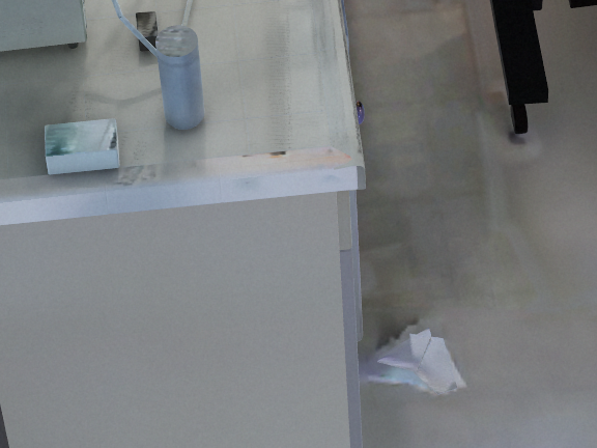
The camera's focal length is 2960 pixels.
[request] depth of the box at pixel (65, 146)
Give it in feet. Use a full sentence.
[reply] The box at pixel (65, 146) has a depth from the camera of 13.3 ft.
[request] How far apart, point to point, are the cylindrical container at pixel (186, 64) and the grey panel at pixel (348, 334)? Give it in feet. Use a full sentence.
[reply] Between the cylindrical container at pixel (186, 64) and the grey panel at pixel (348, 334), the distance is 1.9 ft.
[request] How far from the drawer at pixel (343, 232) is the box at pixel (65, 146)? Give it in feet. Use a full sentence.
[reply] From the box at pixel (65, 146) to the drawer at pixel (343, 232) it is 1.4 ft.
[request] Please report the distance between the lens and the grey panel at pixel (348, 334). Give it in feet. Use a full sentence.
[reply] From the lens, the grey panel at pixel (348, 334) is about 14.4 ft away.
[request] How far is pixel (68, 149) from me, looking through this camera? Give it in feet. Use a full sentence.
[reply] Pixel (68, 149) has a depth from the camera of 13.3 ft.
